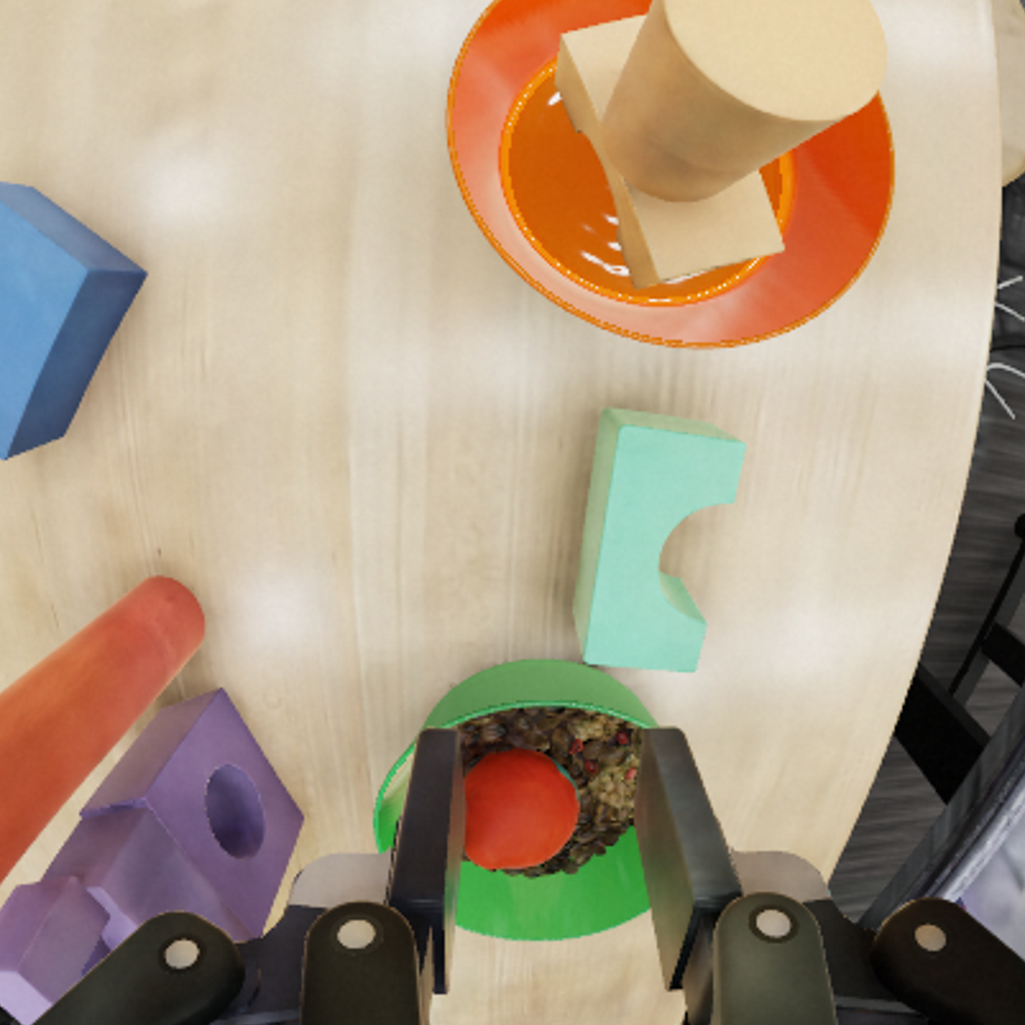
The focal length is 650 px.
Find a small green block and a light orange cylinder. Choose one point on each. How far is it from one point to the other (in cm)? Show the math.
Small green block: at (686, 469), depth: about 17.6 cm
Light orange cylinder: at (762, 47), depth: about 6.8 cm
Difference in the image plane: about 4.7 cm
Depth difference = 17.6 - 6.8 = 10.8 cm
Distance = sqrt(difference in the image plane^2 + depth difference^2) = sqrt(4.7^2 + 10.8^2) = 11.8 cm
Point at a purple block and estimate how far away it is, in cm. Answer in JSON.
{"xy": [236, 847], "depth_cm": 24.3}
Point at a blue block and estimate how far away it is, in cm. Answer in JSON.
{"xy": [37, 305], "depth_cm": 15.0}
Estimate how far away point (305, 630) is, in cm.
24.0
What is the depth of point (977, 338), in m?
0.189
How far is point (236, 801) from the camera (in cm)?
25.2
